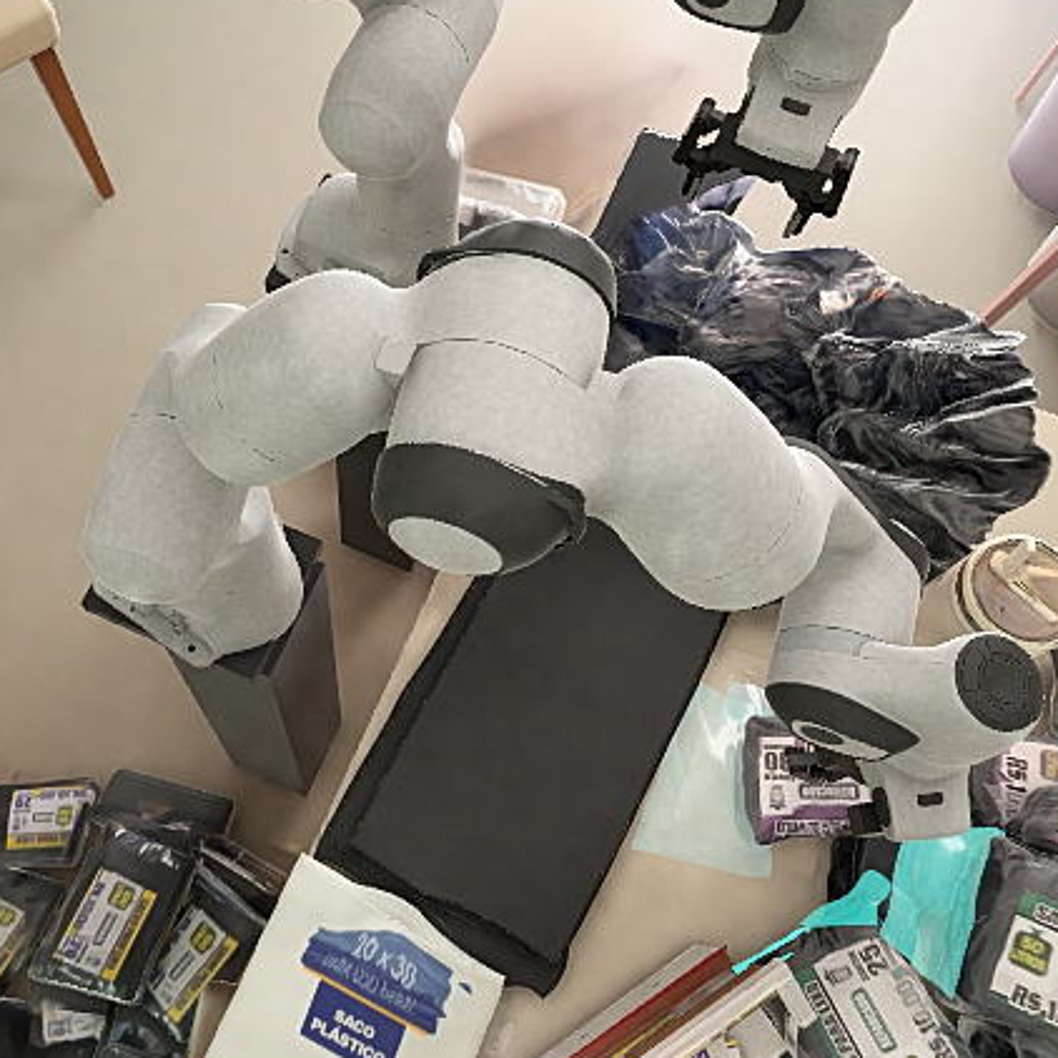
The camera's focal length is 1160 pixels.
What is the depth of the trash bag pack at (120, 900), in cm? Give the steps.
Physical span ≈ 23.2 cm
Edge pixels: (81, 992), (148, 837)
Span in the image = sqrt((148 - 81)^2 + (992 - 837)^2) = 169 px
Distance = focal length * physical span / span in the image = 1160 * 23.2 / 169 = 159.2 cm
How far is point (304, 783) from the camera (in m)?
1.851
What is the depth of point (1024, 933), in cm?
102.9
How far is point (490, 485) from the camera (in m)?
0.609
